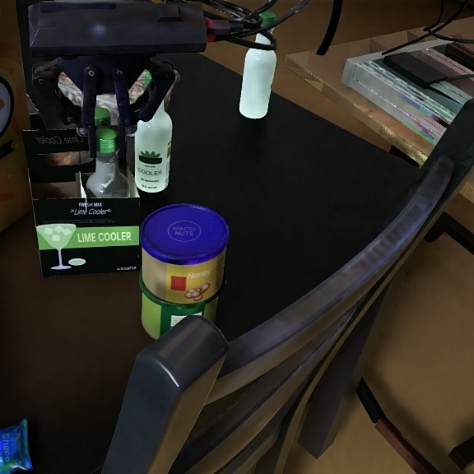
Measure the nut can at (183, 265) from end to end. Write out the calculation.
Actual size: about 10.3 cm
Opposite edges: (183, 204), (183, 303)
Size in pixels = 303 - 204 = 99 px
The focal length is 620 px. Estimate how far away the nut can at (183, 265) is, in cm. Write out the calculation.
Depth = focal length * actual size / size in pixels = 620 * 10.3 / 99 = 64.5 cm
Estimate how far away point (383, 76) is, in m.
1.122
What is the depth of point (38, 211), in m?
0.659
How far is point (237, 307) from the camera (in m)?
0.710
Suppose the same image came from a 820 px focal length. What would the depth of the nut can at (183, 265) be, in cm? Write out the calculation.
Depth = focal length * actual size / size in pixels = 820 * 10.3 / 99 = 85.3 cm
